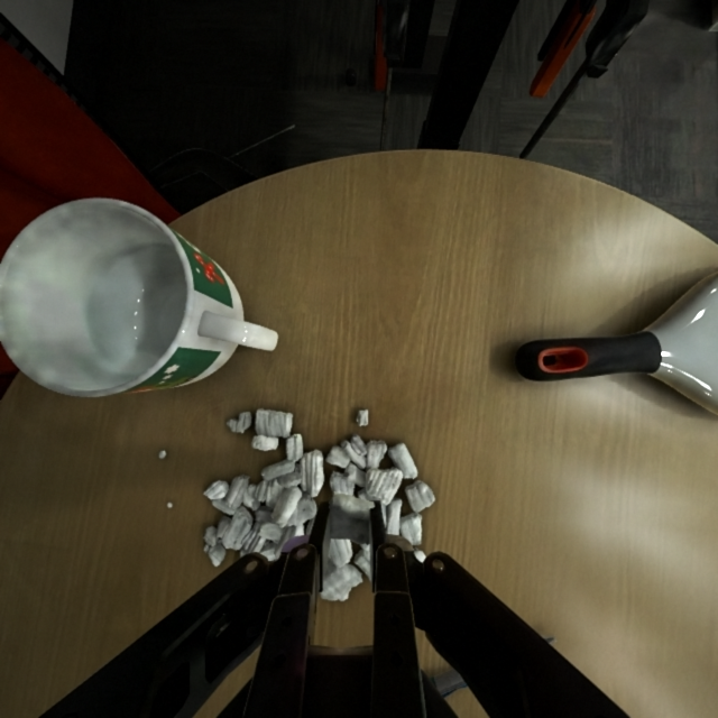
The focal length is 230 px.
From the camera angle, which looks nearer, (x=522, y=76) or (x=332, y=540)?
(x=332, y=540)

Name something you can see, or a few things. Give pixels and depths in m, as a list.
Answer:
- utensil (691, 347): 0.184 m
- white mug (73, 284): 0.168 m

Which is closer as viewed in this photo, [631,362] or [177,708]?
[177,708]

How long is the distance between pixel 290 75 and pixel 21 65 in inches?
52.26

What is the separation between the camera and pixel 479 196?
0.23m

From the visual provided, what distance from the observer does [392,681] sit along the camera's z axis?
53 millimetres

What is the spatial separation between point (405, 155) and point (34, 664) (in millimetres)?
598

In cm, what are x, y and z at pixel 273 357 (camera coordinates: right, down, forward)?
(-8.3, -0.2, 22.2)

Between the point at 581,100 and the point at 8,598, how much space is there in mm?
2014

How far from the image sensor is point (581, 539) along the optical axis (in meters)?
0.21

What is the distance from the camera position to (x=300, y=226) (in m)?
0.23

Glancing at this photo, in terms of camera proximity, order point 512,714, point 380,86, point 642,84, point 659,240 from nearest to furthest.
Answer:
point 512,714, point 659,240, point 380,86, point 642,84

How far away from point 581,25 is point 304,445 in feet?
1.81

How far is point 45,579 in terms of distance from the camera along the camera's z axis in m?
0.21

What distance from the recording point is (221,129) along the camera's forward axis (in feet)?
3.29

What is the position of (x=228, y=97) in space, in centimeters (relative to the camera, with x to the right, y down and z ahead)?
(-57.6, -115.4, 100.8)

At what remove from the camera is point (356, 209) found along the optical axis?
0.746ft

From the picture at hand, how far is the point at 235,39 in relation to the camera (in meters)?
1.02
